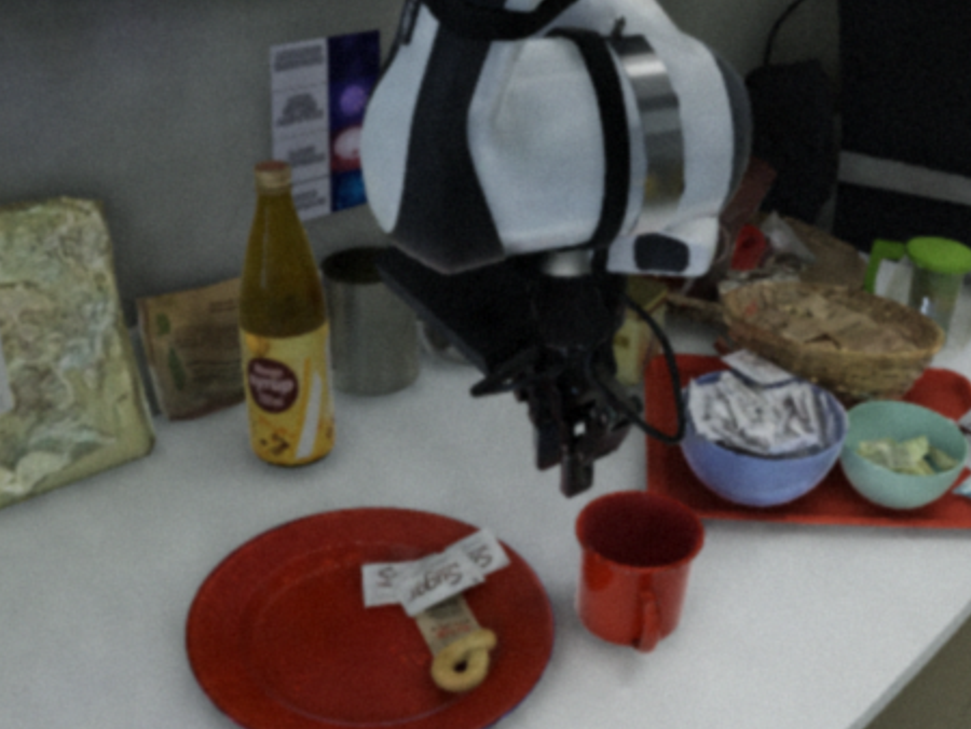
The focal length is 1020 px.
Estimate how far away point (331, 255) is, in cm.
102.5
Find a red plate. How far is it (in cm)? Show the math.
Position in the image: (301, 641)
Edges: (186, 634), (554, 634)
Apparent size = 554 − 186 = 368 px
Physical size ≈ 25.5 cm
Distance = focal length × physical size / apparent size = 1020 × 25.5 / 368 = 70.7 cm
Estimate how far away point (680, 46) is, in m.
0.441
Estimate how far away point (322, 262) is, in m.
1.010
